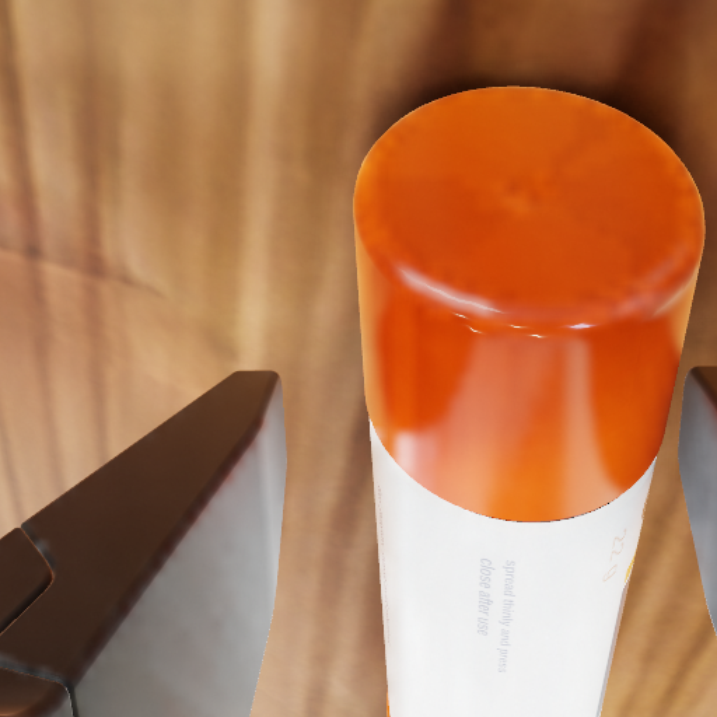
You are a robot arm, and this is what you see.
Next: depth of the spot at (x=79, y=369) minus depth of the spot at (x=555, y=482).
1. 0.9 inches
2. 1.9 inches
2
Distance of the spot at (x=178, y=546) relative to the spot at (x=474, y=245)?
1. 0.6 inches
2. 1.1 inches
2
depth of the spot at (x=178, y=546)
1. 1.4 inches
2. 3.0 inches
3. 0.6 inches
2
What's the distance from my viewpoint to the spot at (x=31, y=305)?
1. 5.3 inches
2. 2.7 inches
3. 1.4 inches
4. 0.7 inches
1
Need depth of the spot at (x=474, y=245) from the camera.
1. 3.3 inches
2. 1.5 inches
1
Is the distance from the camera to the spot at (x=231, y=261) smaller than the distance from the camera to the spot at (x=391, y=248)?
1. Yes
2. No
2
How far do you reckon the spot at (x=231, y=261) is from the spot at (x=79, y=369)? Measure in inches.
1.2 inches
